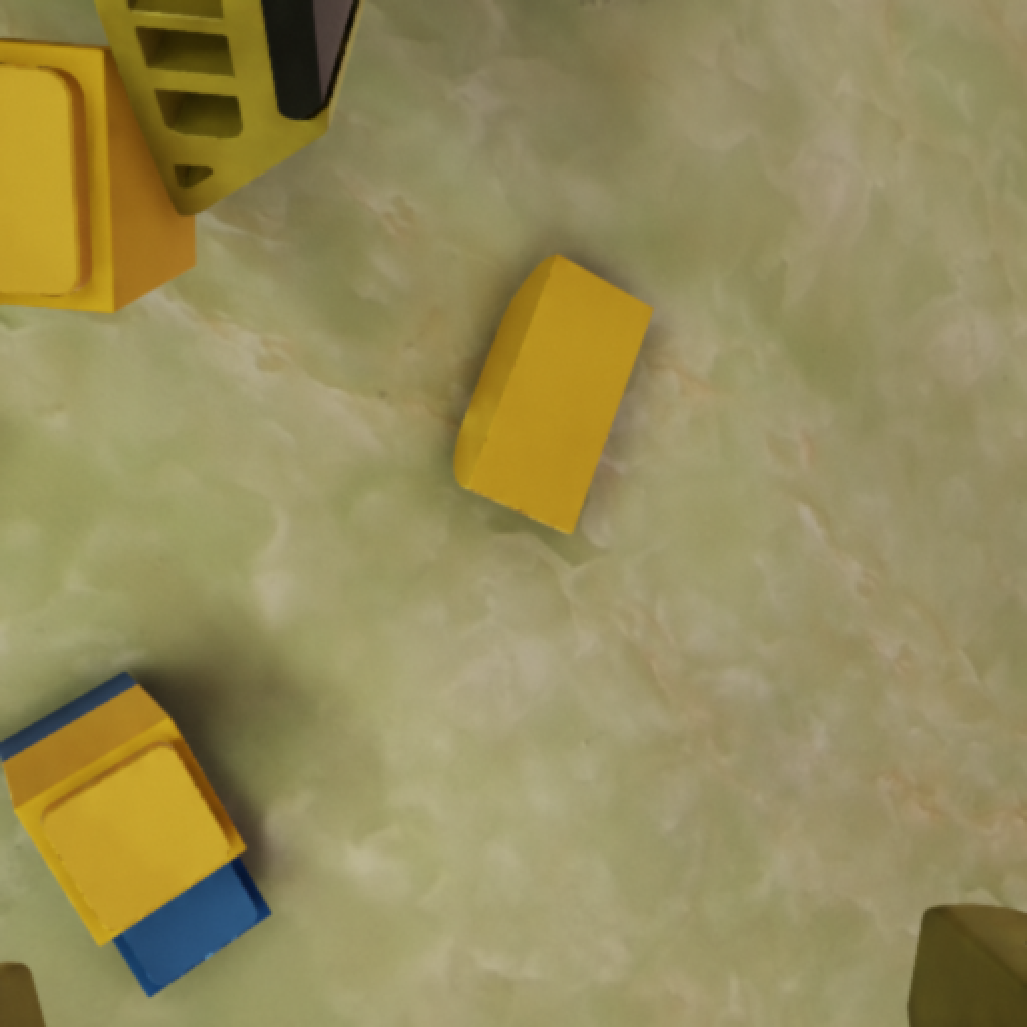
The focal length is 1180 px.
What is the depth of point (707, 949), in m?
0.36
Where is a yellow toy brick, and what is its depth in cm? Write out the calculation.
Location: (568, 307)
Edges: (506, 507), (592, 273)
Span in the image = sqrt((592 - 506)^2 + (507 - 273)^2) = 249 px
Actual span: about 6.4 cm
Distance = focal length * actual span / span in the image = 1180 * 6.4 / 249 = 30.3 cm
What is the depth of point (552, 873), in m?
0.33
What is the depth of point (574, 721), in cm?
33.3
